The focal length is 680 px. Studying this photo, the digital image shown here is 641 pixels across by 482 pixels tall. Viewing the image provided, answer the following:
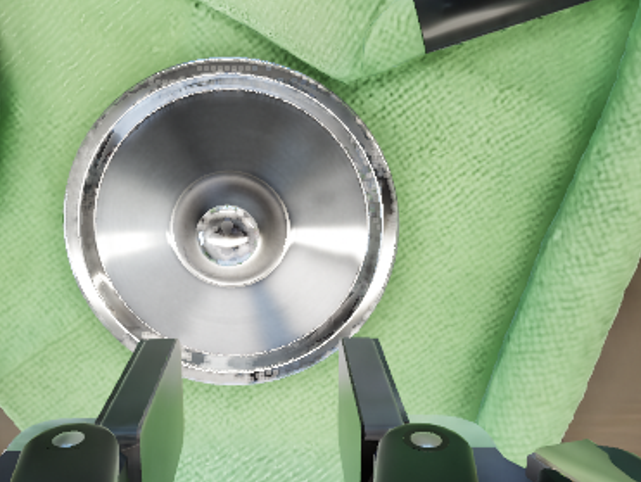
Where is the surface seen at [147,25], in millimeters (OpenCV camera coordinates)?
(-49, -61, 188)

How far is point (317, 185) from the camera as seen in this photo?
0.196 m

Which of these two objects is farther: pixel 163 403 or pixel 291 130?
pixel 291 130

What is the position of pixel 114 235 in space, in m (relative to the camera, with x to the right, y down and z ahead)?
(-0.061, -0.002, 0.198)

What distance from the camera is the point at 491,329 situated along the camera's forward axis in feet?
0.698

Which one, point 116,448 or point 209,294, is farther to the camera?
point 209,294

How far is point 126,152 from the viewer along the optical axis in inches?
7.59

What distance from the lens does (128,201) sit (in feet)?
0.641

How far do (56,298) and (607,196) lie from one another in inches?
6.33

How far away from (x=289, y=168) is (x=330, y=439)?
0.088 metres

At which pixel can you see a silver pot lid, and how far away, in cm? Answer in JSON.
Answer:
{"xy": [208, 199], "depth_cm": 19.4}

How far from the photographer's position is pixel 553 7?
0.185m

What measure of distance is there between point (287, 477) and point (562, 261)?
0.349 ft

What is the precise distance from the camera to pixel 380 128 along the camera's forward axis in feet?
0.649

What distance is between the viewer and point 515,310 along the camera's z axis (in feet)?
0.694

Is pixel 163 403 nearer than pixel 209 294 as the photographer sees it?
Yes

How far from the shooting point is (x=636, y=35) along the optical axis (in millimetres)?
184

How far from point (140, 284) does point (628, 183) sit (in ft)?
0.454
